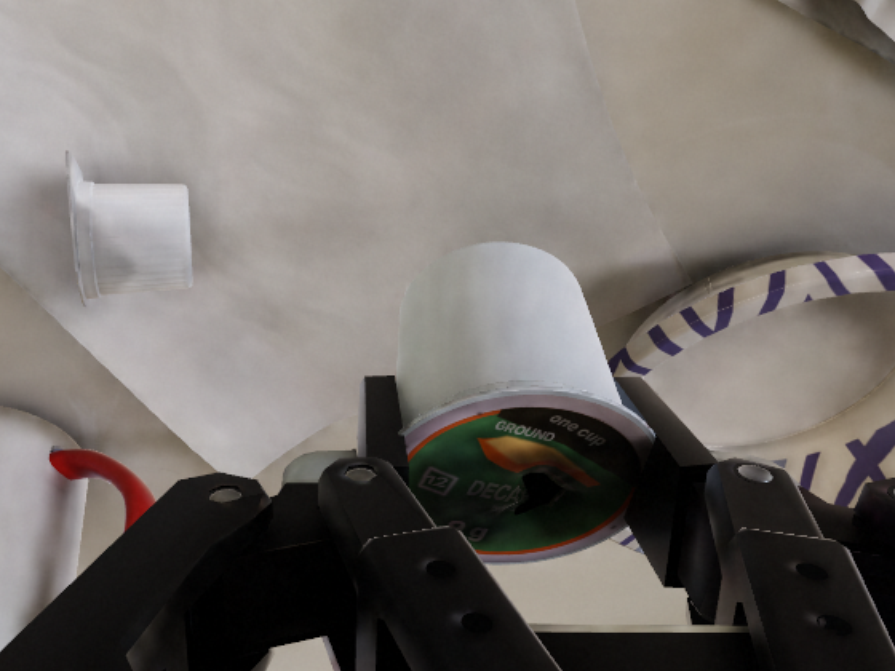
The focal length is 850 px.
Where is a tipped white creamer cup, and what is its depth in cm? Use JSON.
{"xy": [152, 238], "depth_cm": 22.1}
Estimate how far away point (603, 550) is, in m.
0.389
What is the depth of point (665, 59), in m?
0.221
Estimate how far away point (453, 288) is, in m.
0.159
